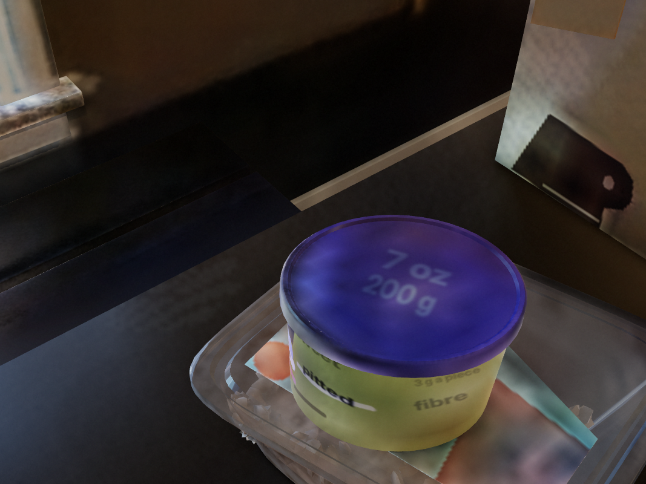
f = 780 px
In the depth comparison of the surface at <20, 173> and the round food container @ <454, 314>, the closer one is the round food container @ <454, 314>.
The direct distance between the surface at <608, 149> and the round food container @ <454, 314> works out to 23.0 centimeters.
The distance from the camera to the surface at <215, 6> is 108.9 centimeters.
The surface at <488, 180> has a depth from the camera of 54.7 centimeters.
Between the surface at <511, 110> and the surface at <64, 211>, the greater distance from the camera belongs to the surface at <64, 211>.
The camera sees the surface at <608, 149> at a depth of 47.3 centimeters.
Going straight from the surface at <505, 33> to the surface at <511, 110> covers 115.1 centimeters.
The actual distance between the surface at <20, 173> and the surface at <64, 211> is close to 13.7 centimeters.
